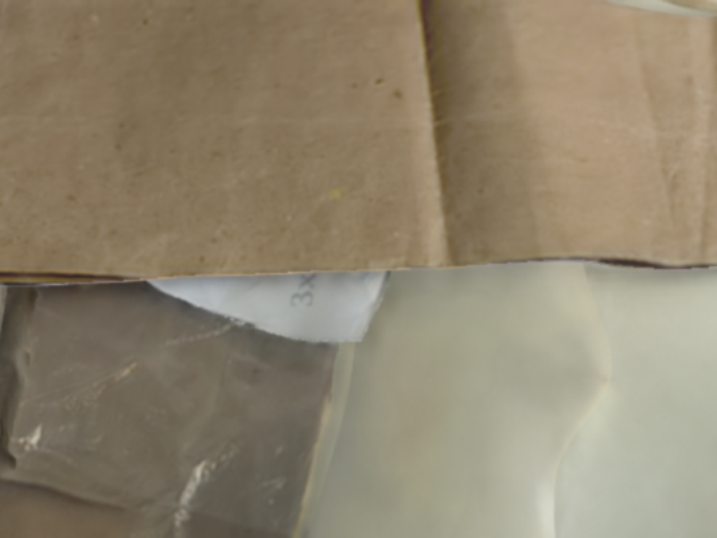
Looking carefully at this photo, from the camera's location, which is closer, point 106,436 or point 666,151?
point 106,436

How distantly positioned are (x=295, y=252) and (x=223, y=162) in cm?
5.3

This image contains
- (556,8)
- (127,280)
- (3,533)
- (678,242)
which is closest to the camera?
(3,533)

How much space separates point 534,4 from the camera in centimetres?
49.6

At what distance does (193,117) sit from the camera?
0.45 metres

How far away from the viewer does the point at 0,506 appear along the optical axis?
393mm

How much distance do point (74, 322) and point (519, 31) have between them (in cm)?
24.8

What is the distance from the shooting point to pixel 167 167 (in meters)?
0.45

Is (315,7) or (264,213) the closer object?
(264,213)

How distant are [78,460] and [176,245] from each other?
3.88 inches

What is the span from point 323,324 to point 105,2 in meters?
0.19

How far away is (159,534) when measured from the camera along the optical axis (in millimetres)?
382

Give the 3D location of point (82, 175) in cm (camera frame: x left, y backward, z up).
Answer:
(12.1, -43.9, 4.1)

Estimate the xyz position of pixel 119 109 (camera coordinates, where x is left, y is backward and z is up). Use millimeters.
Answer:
(108, -451, 72)

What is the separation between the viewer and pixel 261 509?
0.38 metres

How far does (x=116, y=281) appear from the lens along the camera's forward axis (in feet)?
1.39

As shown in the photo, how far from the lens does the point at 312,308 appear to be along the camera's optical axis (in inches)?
16.92
